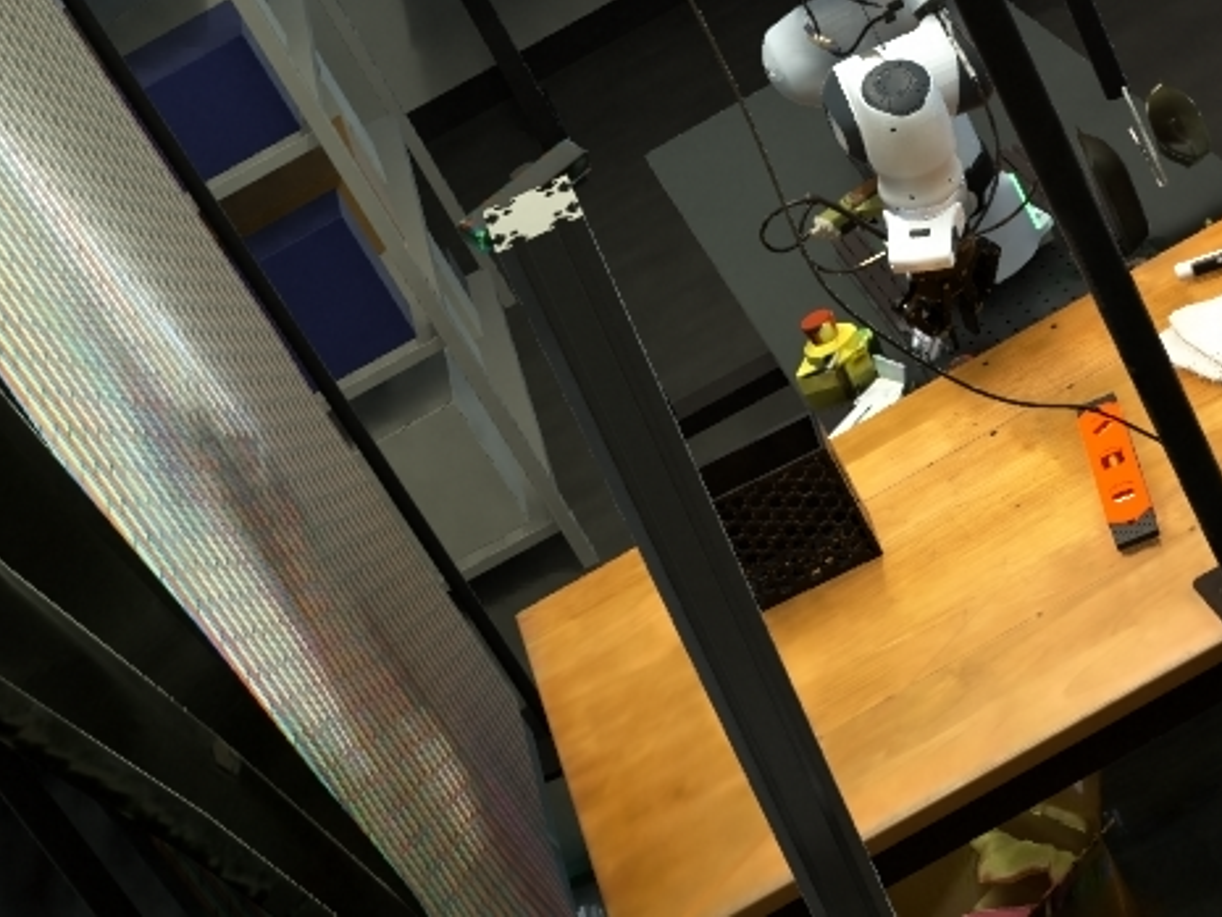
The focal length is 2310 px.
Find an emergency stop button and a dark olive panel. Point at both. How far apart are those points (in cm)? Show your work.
Emergency stop button: pixel (842, 356), depth ~ 271.6 cm
Dark olive panel: pixel (1128, 219), depth ~ 267.1 cm
Gap in the image plane ~ 36.4 cm
Depth gap = 271.6 - 267.1 = 4.5 cm
Distance = sqrt(gap in the image plane**2 + depth gap**2) = sqrt(36.4**2 + 4.5**2) = 36.7 cm
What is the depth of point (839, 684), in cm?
207.6
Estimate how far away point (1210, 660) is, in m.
1.897
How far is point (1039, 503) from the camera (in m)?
2.160
